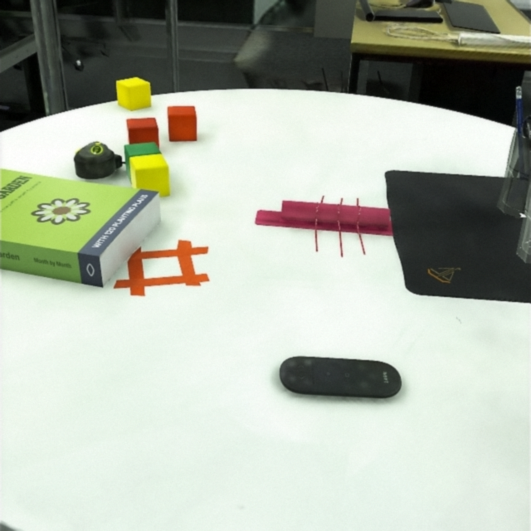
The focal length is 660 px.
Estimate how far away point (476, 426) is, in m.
0.609
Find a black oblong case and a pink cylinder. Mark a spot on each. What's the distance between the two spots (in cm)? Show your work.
Black oblong case: at (315, 381), depth: about 64.0 cm
Pink cylinder: at (326, 220), depth: about 92.3 cm
Gap in the image plane: about 17.9 cm
Depth gap = 92.3 - 64.0 = 28.3 cm
Total distance = sqrt(gap in the image plane^2 + depth gap^2) = sqrt(17.9^2 + 28.3^2) = 33.5 cm
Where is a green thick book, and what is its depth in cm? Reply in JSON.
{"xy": [51, 236], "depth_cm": 79.5}
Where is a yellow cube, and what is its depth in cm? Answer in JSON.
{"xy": [147, 170], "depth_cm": 96.2}
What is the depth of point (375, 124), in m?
1.299
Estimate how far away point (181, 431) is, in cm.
59.1
